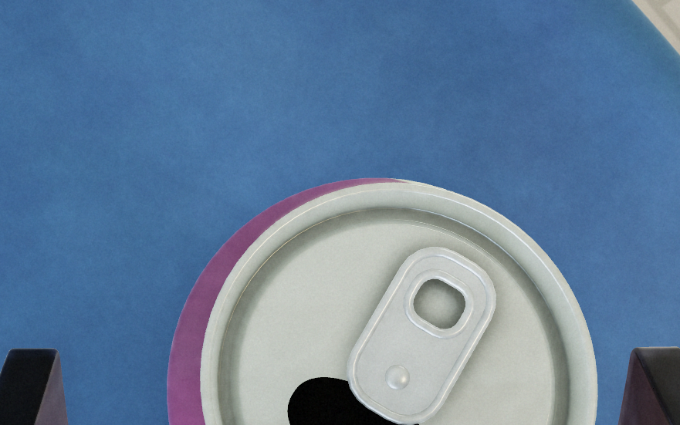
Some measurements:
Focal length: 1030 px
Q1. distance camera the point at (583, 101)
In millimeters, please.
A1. About 276 millimeters.

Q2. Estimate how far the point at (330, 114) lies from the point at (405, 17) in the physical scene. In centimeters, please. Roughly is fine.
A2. Close to 3 centimeters.

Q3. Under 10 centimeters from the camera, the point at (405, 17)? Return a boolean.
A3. False

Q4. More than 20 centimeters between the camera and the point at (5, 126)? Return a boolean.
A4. True

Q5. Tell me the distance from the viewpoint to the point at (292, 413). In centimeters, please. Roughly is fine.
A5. The depth is 14 centimeters.

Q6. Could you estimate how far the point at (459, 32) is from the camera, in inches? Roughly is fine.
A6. Somewhere near 11 inches.

